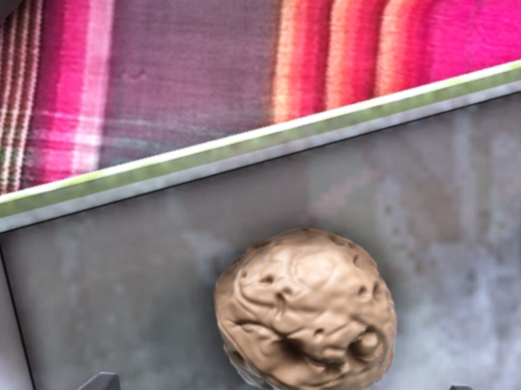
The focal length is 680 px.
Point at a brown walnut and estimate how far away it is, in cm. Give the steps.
Pixel: (334, 309)
Opposite edges: (223, 346), (388, 290)
Apparent span = sqrt((388 - 223)^2 + (346 - 290)^2) = 174 px
Real span ≈ 3.0 cm
Distance = focal length * real span / apparent span = 680 * 3.0 / 174 = 11.7 cm
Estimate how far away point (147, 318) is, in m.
0.139
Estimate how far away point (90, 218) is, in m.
0.140
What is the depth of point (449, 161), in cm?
13.9
